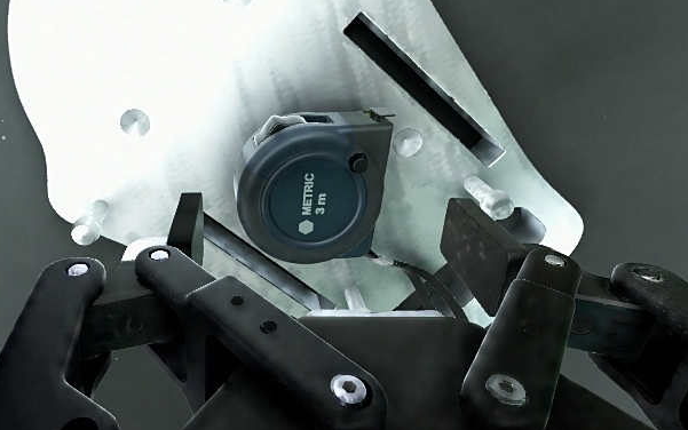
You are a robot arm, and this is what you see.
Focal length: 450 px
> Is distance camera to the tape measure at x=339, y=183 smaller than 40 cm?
yes
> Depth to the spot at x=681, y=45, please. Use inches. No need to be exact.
~10 in
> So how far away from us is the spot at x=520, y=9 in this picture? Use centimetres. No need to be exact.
~21 cm
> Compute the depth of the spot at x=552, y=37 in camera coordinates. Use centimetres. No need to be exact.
~22 cm
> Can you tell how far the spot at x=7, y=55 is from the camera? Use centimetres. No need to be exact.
~17 cm
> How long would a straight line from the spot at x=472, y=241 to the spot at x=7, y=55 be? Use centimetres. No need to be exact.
~20 cm
